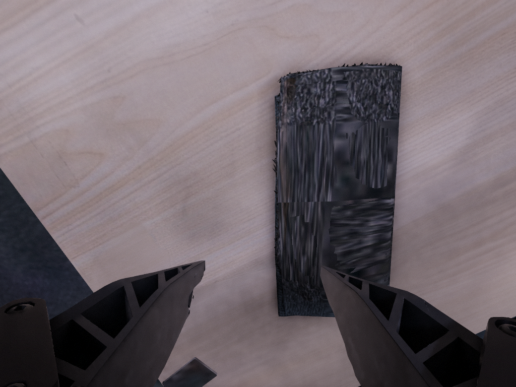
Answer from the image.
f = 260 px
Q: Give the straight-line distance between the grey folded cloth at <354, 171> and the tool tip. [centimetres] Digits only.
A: 8
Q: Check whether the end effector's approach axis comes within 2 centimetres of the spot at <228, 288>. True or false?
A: false
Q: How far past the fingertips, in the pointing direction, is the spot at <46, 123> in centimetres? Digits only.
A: 5
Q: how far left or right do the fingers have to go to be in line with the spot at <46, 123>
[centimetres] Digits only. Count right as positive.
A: -13
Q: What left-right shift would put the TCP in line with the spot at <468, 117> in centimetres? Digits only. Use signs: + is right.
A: +12
